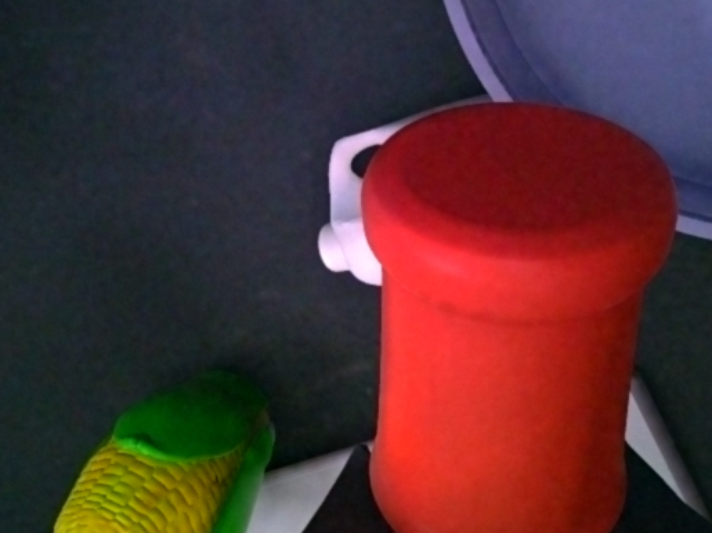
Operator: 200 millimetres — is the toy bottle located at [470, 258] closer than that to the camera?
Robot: yes
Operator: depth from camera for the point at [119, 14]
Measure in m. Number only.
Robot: 0.292
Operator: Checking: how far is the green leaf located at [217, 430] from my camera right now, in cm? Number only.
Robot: 29.1
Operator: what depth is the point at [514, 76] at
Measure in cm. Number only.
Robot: 20.8
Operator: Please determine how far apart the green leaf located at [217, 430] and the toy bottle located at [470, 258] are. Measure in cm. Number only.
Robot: 20.9
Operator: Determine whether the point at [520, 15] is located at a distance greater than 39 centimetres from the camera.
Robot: no
